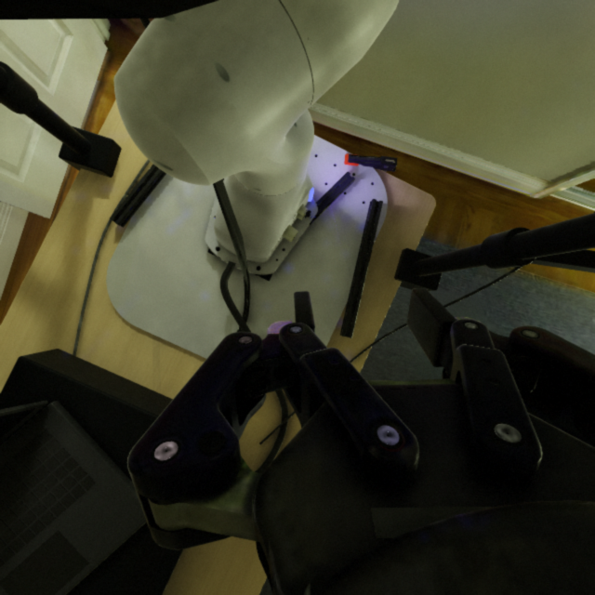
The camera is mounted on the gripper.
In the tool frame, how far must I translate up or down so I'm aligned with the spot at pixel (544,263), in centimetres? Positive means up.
-4.5
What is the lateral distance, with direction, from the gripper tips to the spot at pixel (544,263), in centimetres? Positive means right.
26.3
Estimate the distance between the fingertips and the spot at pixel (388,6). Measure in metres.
0.247
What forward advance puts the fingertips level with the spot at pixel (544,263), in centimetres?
20.7
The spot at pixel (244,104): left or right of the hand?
left
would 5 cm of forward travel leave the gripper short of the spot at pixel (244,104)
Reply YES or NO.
YES
